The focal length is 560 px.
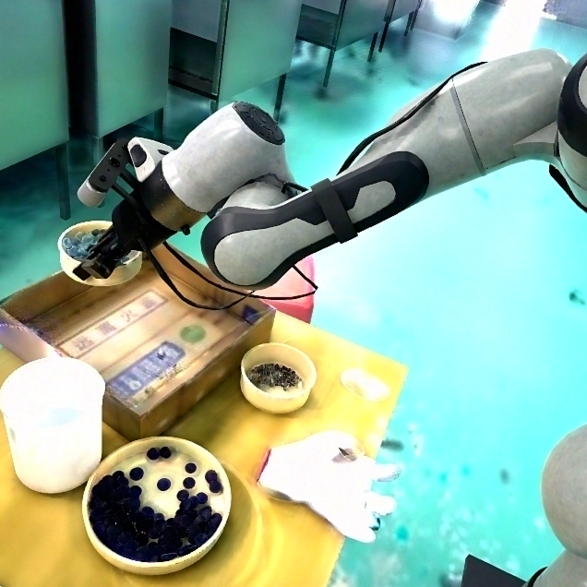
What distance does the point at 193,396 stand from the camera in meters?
0.851

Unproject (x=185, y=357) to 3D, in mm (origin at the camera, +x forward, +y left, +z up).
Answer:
(931, 178, -106)

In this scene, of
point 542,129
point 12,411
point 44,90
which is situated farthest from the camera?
point 44,90

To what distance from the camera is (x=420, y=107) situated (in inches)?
22.15

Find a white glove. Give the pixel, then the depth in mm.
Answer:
(327, 477), 782 mm

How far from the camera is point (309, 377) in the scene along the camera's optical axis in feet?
3.043

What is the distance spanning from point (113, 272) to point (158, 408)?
0.211 meters

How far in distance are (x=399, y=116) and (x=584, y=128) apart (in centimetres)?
19.2

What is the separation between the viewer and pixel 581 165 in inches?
19.76

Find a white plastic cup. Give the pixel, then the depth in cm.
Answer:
[63, 422], 78.3 cm

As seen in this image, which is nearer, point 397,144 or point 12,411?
point 397,144

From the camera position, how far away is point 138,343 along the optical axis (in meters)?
0.934

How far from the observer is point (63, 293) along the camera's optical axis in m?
0.961

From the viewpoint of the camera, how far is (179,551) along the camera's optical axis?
2.200 ft

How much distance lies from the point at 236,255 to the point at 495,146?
285 mm

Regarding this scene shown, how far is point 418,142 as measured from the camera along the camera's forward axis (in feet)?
1.850

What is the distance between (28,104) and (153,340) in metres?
1.453

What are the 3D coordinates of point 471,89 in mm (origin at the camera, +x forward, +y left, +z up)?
(557, -176, 202)

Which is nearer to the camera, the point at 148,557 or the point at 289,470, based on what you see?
the point at 148,557
